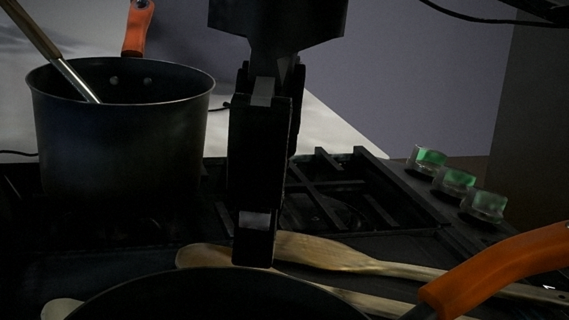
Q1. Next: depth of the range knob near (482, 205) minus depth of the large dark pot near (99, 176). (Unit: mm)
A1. Approx. 165mm

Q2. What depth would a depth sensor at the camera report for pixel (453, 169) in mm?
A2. Approx. 893mm

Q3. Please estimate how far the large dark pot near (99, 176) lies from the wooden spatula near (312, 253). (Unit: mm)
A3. Approx. 219mm

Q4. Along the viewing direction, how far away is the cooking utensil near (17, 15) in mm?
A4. Approx. 754mm

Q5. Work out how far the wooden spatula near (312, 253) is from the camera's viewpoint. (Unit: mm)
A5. Approx. 661mm

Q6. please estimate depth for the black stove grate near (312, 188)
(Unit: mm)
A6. Approx. 822mm

